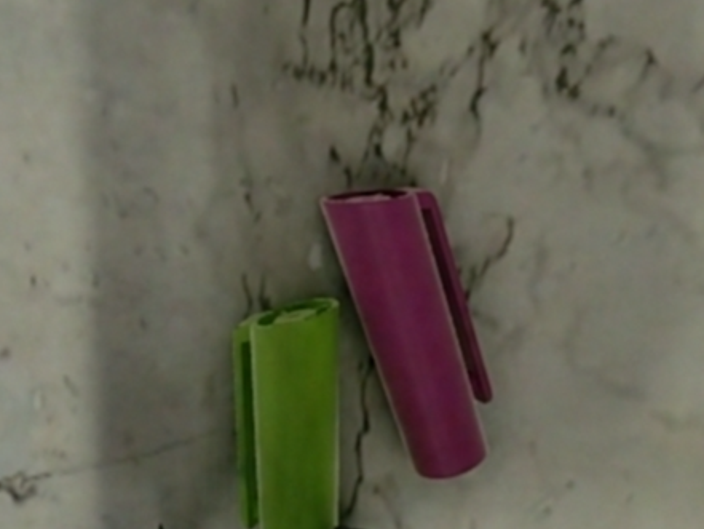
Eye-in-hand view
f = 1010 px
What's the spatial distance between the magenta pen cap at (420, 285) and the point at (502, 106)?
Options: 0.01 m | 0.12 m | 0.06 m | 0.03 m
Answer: 0.03 m
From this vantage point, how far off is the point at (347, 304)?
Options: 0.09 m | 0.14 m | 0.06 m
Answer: 0.14 m
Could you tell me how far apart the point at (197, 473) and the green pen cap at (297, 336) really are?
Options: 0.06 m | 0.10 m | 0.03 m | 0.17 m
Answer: 0.03 m
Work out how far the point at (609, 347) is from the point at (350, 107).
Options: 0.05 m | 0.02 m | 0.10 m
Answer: 0.05 m
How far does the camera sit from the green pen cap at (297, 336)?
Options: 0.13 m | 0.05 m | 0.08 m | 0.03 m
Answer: 0.13 m
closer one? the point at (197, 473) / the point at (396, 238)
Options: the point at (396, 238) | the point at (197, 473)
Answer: the point at (396, 238)
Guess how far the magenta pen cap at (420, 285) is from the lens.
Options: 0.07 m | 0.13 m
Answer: 0.13 m
